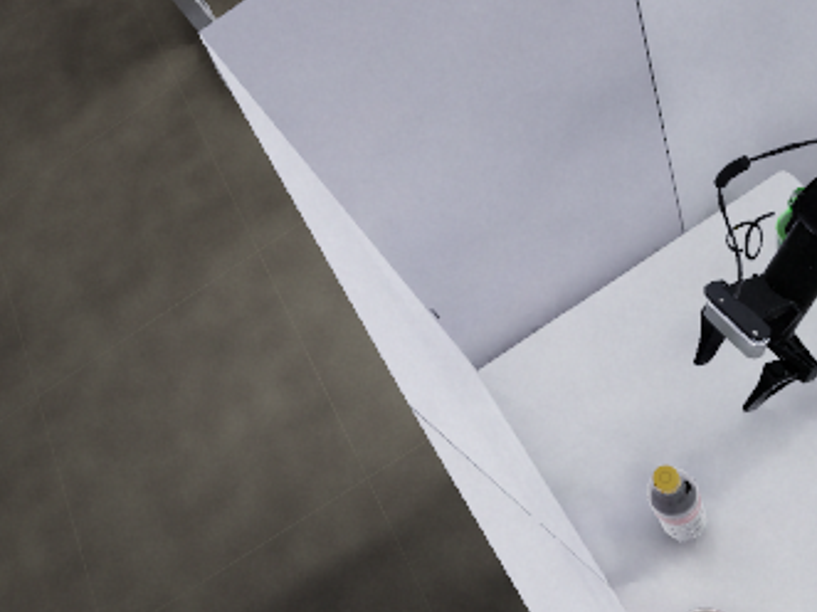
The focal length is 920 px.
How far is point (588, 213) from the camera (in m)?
1.29
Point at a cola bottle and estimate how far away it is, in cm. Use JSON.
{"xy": [684, 516], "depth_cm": 111.6}
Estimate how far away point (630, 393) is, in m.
1.36
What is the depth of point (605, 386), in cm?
138.0
